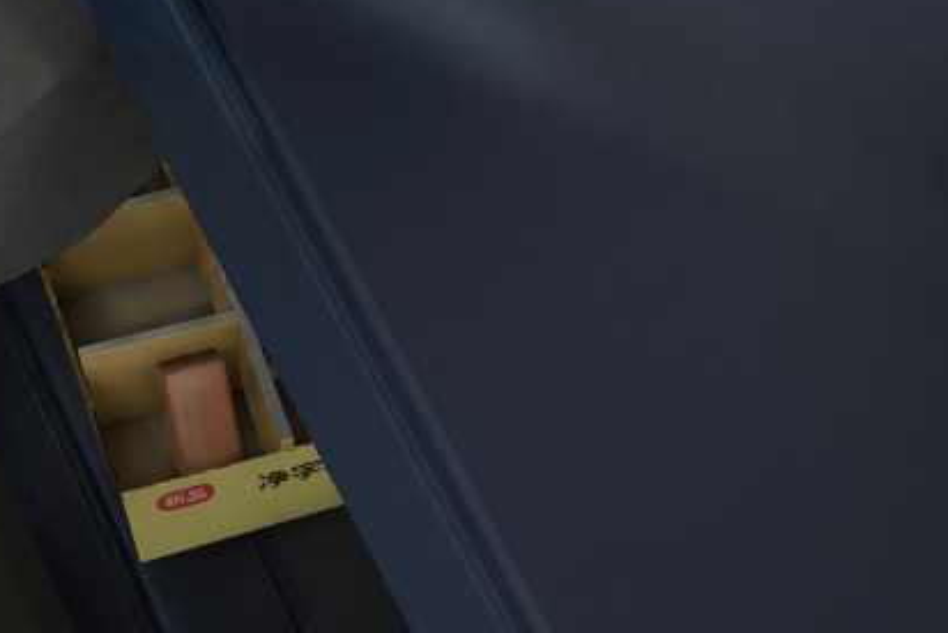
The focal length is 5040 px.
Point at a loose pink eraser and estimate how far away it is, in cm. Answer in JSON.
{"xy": [194, 447], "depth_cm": 194.9}
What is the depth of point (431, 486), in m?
1.627
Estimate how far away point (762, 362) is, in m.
1.642
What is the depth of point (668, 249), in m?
1.659
